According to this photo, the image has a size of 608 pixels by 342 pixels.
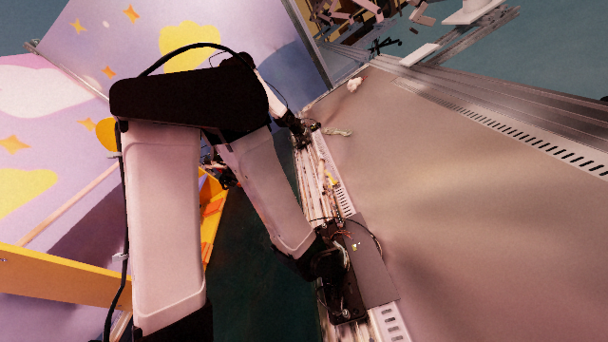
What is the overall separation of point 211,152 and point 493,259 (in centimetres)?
74.7

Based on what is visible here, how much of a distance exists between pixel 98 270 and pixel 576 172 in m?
0.94

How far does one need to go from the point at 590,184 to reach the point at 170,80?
0.54 metres

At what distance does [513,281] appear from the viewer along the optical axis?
9.49 inches

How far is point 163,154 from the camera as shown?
151mm

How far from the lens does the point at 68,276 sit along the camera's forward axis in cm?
40.4

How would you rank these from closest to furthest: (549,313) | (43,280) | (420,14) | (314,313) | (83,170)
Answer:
(549,313) → (314,313) → (43,280) → (420,14) → (83,170)

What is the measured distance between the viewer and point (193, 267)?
17.4 centimetres

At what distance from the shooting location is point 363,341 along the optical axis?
28.9 cm

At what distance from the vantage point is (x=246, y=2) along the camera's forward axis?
2.558 feet

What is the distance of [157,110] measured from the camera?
0.13m

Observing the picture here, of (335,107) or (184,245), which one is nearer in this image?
(184,245)

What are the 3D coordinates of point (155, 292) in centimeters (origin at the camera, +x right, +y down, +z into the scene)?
(-13.0, 10.6, 15.3)

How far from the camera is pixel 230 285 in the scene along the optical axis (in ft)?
1.70

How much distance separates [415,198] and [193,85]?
1.408 feet

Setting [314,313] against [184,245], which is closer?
[184,245]

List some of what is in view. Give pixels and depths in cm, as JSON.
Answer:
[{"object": "yellow shelf", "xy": [27, 272], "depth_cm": 37.4}, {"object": "orange cleaning sponge", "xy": [218, 206], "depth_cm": 81.6}]

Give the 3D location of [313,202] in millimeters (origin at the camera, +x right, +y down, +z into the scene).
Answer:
(31, 99, 545)
